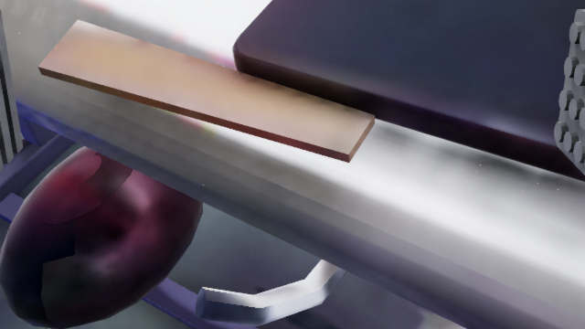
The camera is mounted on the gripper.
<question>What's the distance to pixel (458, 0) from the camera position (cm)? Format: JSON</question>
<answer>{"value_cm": 18.7}</answer>
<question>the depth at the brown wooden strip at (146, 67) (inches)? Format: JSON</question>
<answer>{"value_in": 7.5}</answer>
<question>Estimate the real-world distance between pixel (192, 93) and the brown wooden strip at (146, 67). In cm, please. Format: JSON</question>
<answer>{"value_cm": 1.8}</answer>
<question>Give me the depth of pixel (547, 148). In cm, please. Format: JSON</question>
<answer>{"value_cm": 15.0}</answer>
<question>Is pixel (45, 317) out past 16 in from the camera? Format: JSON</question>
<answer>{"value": false}</answer>
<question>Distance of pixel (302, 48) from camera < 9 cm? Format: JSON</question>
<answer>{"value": false}</answer>
